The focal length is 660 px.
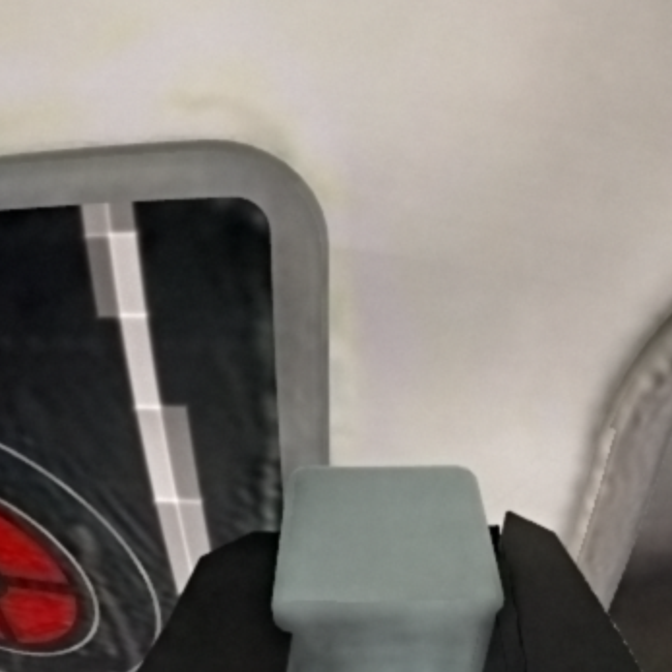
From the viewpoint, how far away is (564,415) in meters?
0.110

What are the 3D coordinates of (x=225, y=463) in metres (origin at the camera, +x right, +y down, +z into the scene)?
(-0.019, 0.022, 0.111)

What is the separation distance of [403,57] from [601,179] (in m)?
0.035

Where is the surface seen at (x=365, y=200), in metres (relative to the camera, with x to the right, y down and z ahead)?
(0.004, -0.020, 0.093)

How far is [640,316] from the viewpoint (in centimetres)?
10.1

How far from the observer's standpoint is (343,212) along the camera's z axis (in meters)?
0.094

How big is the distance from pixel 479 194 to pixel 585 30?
2.9 centimetres

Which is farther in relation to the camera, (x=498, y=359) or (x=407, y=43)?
(x=498, y=359)

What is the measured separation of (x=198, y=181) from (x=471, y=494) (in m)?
0.055

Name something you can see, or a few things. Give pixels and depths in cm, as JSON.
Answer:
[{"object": "block", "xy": [403, 566], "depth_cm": 6.6}]

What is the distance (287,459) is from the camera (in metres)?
0.110

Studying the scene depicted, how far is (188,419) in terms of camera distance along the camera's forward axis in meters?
0.107

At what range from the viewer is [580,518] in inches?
4.68

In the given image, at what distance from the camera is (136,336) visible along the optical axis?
10.0cm

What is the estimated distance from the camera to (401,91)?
86 mm
